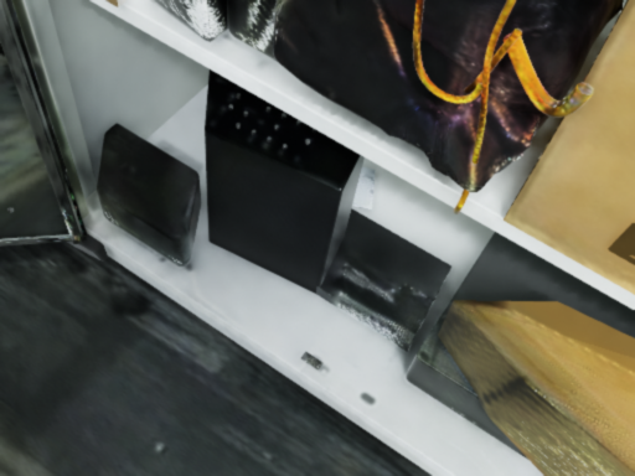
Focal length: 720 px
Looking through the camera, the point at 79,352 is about 111 cm away.
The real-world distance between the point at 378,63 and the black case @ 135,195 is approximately 56 cm.
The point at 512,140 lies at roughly 49 cm from the camera.
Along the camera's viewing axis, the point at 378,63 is 47 cm out.
